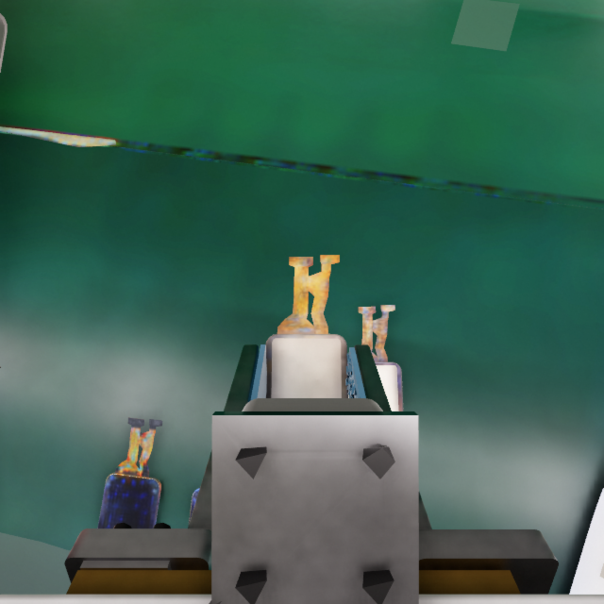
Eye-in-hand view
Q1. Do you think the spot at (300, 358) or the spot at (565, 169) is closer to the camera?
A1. The spot at (300, 358)

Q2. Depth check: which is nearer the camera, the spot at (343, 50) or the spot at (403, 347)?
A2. The spot at (403, 347)

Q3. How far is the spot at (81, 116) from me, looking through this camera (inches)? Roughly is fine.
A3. 12 inches

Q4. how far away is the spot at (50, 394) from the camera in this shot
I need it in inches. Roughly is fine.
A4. 11 inches

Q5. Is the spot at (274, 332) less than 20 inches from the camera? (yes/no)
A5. Yes

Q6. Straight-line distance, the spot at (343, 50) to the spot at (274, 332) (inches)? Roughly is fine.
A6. 8 inches

